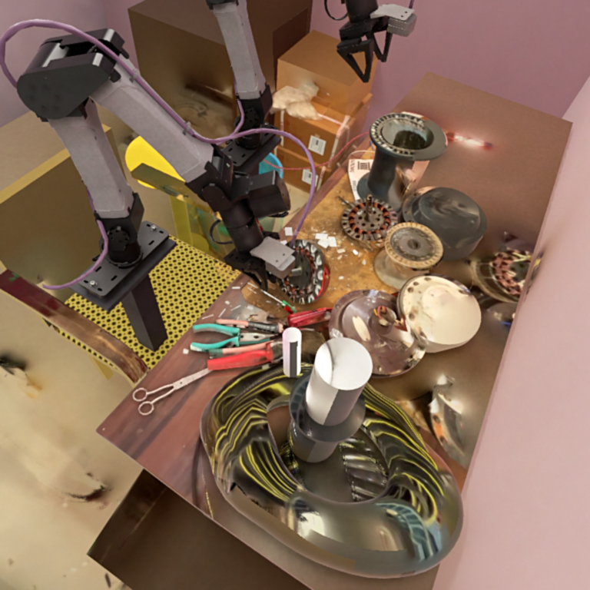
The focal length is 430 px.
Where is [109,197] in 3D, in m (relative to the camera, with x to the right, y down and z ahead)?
(-0.309, -0.162, 0.714)

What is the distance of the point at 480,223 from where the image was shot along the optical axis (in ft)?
3.312

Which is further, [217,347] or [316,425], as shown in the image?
[217,347]

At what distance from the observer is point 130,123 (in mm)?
602

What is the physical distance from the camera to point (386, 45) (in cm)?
87.4

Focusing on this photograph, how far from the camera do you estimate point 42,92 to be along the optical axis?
0.542 meters

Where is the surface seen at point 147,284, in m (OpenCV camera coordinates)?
(-0.332, -0.023, 0.964)

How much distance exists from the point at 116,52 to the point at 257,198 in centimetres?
28.4

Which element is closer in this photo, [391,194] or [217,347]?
[217,347]

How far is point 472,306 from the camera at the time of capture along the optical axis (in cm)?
82.6

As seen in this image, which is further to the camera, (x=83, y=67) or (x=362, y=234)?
(x=362, y=234)

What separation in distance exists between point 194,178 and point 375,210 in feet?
1.628

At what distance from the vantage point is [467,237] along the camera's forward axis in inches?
38.56

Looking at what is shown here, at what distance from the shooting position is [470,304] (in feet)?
2.713

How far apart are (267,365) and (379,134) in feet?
1.897

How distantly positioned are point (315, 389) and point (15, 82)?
555mm

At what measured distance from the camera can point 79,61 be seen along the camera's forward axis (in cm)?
52.0

